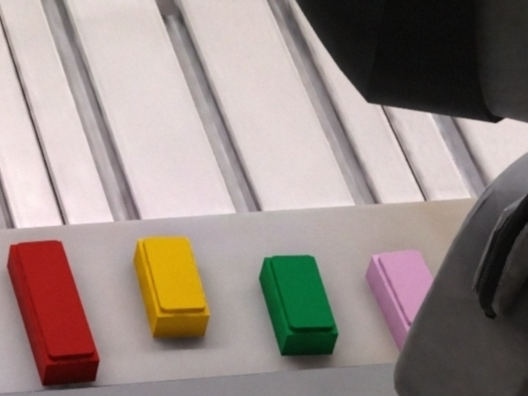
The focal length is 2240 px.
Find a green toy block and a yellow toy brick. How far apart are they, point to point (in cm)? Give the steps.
Green toy block: pixel (310, 332), depth ≈ 65.6 cm
Yellow toy brick: pixel (167, 267), depth ≈ 66.4 cm
Offset across the image ≈ 4.6 cm
Depth offset = 66.4 - 65.6 = 0.8 cm
Straight-line distance = sqrt(offset across the image^2 + depth offset^2) = sqrt(4.6^2 + 0.8^2) = 4.7 cm
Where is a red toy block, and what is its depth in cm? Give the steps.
Position in the image: (29, 266)
Edge pixels: (22, 321), (81, 304)
Span in the image = sqrt((81 - 22)^2 + (321 - 304)^2) = 61 px
True span ≈ 1.9 cm
Depth = focal length * true span / span in the image = 2240 * 1.9 / 61 = 69.8 cm
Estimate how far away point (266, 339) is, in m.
0.665
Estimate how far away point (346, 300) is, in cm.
68.0
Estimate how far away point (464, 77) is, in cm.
40.0
